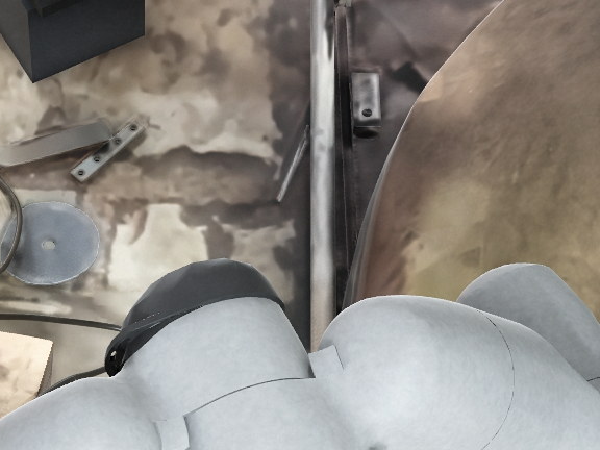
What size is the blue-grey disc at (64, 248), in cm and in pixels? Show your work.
True span ≈ 8.3 cm
Edge pixels: (20, 236), (96, 257)
Apparent span = √((96 − 20)² + (257 − 236)²) = 79 px
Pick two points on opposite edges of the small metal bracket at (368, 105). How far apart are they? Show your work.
True span ≈ 3.3 cm
Edge pixels: (351, 106), (381, 105)
Apparent span = √((381 − 351)² + (106 − 105)²) = 30 px
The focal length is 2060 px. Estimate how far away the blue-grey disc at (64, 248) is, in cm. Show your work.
Depth = focal length × true span ÷ apparent span = 2060 × 8.3 ÷ 79 = 216.4 cm
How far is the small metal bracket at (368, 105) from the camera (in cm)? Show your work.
Depth = focal length × true span ÷ apparent span = 2060 × 3.3 ÷ 30 = 226.6 cm
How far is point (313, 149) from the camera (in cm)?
219.9
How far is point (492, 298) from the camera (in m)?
1.530
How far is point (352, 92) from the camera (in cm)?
224.2
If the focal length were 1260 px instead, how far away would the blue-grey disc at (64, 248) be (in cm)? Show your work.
Depth = focal length × true span ÷ apparent span = 1260 × 8.3 ÷ 79 = 132.4 cm
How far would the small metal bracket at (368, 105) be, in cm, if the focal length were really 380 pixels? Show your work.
Depth = focal length × true span ÷ apparent span = 380 × 3.3 ÷ 30 = 41.8 cm
